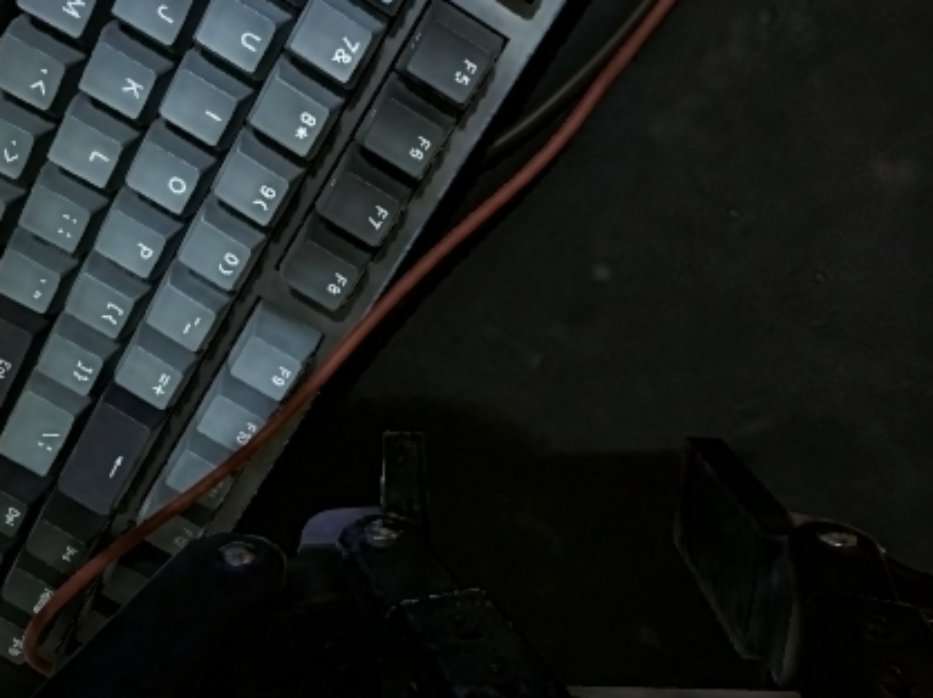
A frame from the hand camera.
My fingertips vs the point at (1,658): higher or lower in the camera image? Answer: The fingertips are higher in the camera image.
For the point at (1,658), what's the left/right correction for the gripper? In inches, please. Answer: Just about 6.5 in to the left.
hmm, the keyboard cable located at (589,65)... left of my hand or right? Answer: Right, as far as I can tell.
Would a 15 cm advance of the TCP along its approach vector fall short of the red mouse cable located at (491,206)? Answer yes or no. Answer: No.
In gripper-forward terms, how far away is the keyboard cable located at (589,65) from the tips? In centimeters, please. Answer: 7.2 cm.
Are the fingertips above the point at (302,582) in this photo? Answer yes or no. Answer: Yes.
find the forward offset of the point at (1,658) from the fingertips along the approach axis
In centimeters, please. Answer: Approx. 11.3 cm.
